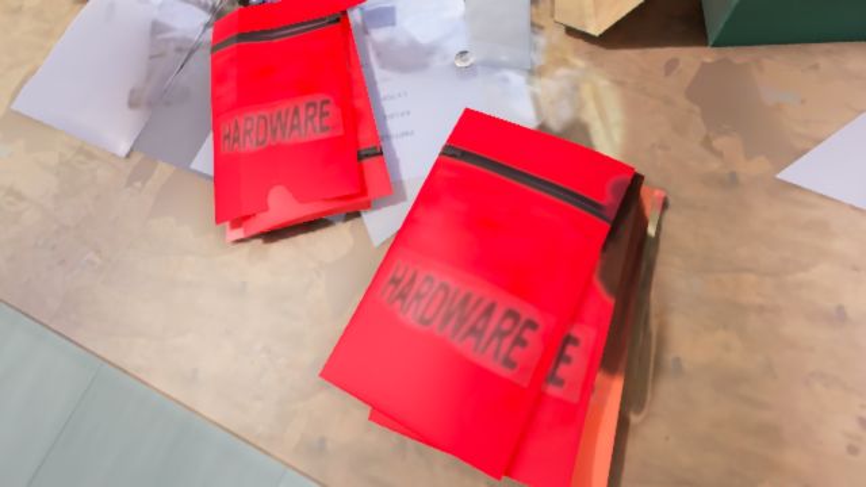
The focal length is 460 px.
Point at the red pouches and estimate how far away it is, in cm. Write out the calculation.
Location: (510, 245)
Edges: (408, 429), (538, 131)
Apparent span = √((538 − 408)² + (429 − 131)²) = 325 px
Physical span ≈ 19.9 cm
Depth = focal length × physical span / apparent span = 460 × 19.9 / 325 = 28.2 cm
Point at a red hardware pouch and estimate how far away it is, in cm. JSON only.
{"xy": [295, 80], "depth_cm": 37.1}
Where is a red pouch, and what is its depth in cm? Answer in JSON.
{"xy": [568, 391], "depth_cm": 25.9}
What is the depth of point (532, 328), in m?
0.257
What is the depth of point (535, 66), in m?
0.374
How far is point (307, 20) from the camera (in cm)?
39.0
